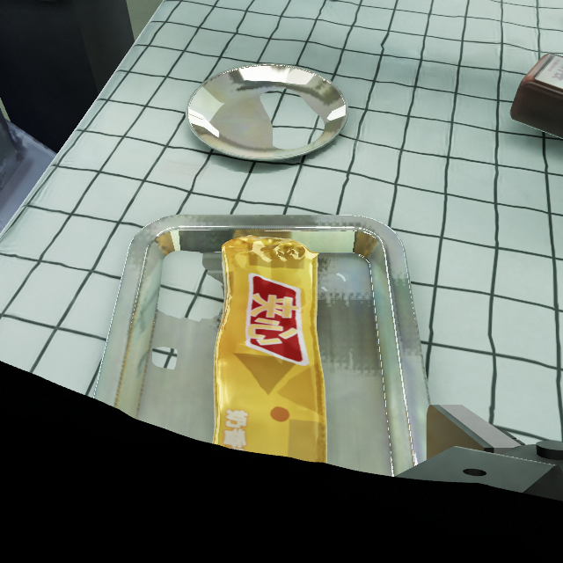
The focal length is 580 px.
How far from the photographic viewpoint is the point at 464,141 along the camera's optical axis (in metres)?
0.47

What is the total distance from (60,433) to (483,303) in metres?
0.38

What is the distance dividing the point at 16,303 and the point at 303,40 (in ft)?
1.22

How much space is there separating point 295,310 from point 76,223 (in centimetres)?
19.0

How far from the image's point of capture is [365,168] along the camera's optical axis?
1.458ft

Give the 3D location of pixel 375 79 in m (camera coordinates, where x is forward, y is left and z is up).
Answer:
(0.531, -0.085, 0.184)

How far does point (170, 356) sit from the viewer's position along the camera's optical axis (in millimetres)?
343

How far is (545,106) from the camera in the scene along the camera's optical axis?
43.7cm

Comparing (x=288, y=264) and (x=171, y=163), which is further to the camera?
(x=171, y=163)

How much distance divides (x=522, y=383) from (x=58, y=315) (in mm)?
281

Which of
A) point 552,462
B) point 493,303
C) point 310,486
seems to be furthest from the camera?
point 493,303

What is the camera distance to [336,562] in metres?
0.02

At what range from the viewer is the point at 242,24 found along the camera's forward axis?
23.32 inches

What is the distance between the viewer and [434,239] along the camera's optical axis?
404 millimetres

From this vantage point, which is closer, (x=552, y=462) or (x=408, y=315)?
(x=552, y=462)

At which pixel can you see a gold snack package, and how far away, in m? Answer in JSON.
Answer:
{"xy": [257, 305], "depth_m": 0.314}

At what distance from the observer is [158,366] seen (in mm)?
339

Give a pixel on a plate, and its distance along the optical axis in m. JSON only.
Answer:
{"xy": [244, 125], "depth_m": 0.484}

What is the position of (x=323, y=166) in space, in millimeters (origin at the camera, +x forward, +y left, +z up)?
(445, -32, 88)
